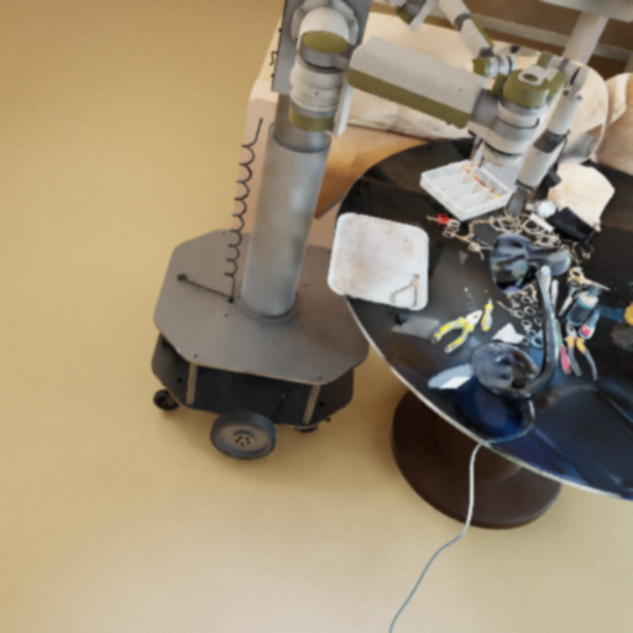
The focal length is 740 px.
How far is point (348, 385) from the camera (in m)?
2.30
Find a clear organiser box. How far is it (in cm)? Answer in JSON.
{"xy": [438, 181], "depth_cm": 200.7}
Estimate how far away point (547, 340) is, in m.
1.46
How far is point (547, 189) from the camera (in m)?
2.16
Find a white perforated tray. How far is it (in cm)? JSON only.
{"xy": [365, 242], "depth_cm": 182.1}
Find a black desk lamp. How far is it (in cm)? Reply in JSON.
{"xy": [507, 367], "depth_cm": 156.4}
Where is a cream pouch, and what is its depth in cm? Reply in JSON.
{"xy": [584, 189], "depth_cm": 214.0}
